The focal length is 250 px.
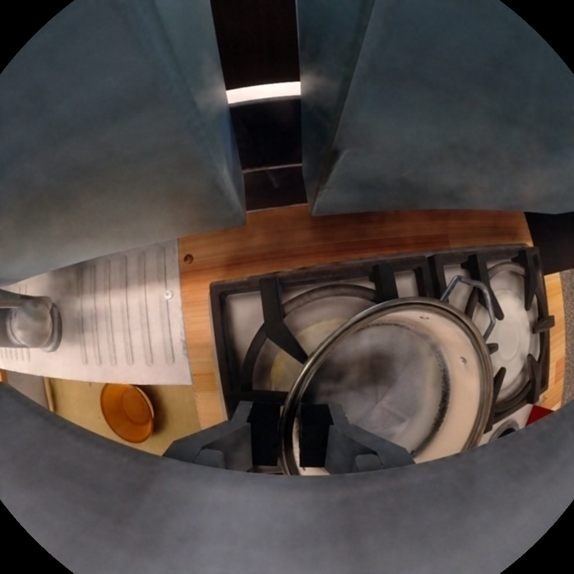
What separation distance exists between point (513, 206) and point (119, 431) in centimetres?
42.2

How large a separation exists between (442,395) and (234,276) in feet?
0.478

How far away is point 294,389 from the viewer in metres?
0.072

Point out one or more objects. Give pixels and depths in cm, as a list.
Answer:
- faucet lever (24, 319): 10.0 cm
- orange bowl (134, 410): 23.4 cm

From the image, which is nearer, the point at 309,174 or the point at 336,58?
the point at 336,58

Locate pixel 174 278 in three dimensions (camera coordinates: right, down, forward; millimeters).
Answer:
(-79, -6, 160)

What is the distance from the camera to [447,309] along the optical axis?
0.082m

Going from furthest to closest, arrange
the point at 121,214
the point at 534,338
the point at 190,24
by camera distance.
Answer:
the point at 534,338 > the point at 121,214 > the point at 190,24

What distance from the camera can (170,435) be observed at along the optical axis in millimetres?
232

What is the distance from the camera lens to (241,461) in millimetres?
60

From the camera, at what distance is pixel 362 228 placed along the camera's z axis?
162 mm

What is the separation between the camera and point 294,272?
0.449ft

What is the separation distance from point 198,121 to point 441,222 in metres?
0.192

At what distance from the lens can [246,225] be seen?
0.163 m

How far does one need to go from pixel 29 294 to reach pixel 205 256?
0.221 metres

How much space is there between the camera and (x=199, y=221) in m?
0.090

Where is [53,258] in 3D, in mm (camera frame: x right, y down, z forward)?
(-117, -14, 83)

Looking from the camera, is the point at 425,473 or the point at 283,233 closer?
the point at 425,473
